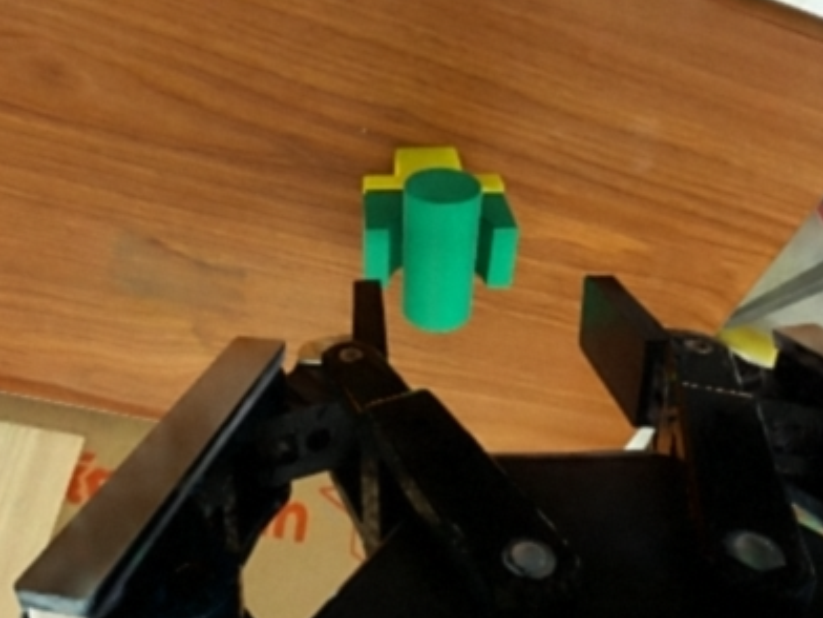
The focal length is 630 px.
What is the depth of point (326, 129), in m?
0.301
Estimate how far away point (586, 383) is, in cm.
39.5
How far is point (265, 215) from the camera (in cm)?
32.5
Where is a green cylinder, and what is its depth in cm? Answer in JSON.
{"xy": [433, 202], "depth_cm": 22.6}
